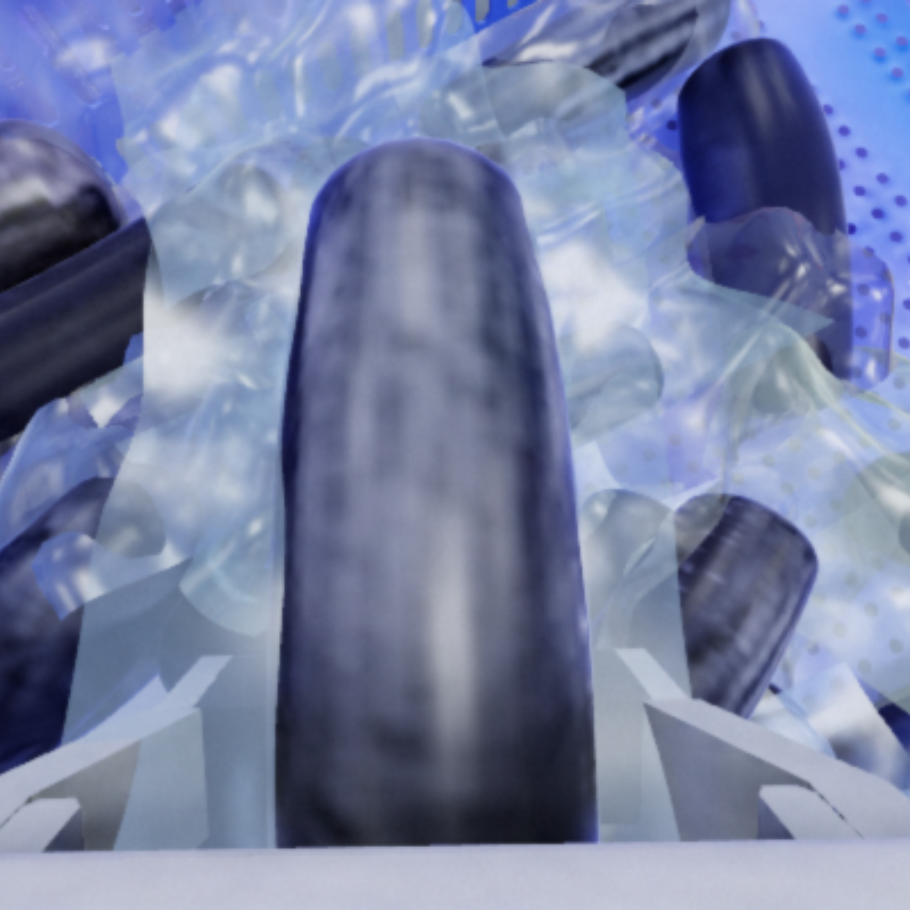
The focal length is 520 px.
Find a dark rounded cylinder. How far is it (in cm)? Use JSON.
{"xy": [326, 472], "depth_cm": 6.3}
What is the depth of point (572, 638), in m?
0.06
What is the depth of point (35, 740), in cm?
12.3
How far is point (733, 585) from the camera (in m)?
0.14
